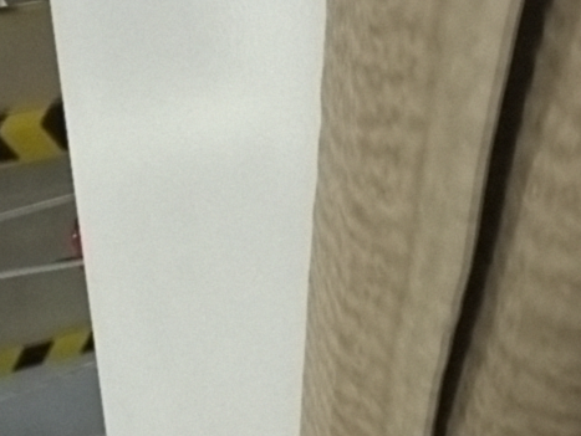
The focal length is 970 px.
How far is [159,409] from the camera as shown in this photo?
1.654 feet

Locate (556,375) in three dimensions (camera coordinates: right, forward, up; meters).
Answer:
(0.041, 0.151, -0.024)

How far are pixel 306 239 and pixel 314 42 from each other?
5.8cm

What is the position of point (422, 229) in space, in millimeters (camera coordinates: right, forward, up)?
(22, 166, -2)

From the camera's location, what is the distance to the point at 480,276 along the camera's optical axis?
17.6cm

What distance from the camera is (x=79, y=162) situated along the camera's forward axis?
1.798 feet

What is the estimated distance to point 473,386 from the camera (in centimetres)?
17.5

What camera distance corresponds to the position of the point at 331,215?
0.206 m

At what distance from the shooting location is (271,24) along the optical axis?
0.258 meters

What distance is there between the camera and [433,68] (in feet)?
0.494

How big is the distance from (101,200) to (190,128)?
186 millimetres

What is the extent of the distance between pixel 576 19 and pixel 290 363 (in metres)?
0.191

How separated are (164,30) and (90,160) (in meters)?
0.188

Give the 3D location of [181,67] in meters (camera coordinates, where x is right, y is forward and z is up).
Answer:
(-0.038, 0.337, 0.052)

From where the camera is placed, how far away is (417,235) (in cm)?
16.8

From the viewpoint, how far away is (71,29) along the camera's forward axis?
484 millimetres
